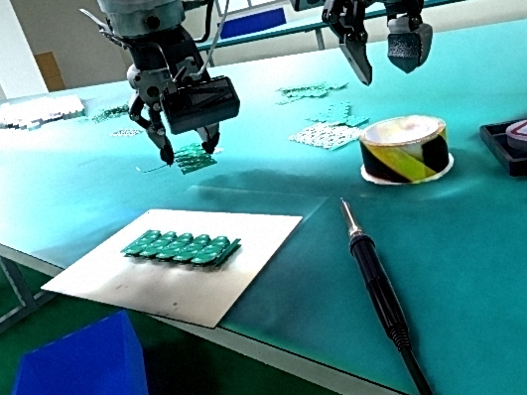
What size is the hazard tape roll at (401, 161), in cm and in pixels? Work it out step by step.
Physical span ≈ 8.4 cm
Edges: (362, 155), (447, 145)
Apparent span = √((447 - 362)² + (155 - 145)²) = 86 px
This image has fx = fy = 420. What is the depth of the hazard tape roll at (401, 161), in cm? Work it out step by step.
Depth = focal length × physical span / apparent span = 420 × 8.4 / 86 = 41.0 cm
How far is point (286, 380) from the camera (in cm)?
112.7
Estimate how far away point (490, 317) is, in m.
0.24
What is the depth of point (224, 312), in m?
0.29
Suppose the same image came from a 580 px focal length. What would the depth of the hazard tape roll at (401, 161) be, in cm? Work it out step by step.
Depth = focal length × physical span / apparent span = 580 × 8.4 / 86 = 56.7 cm
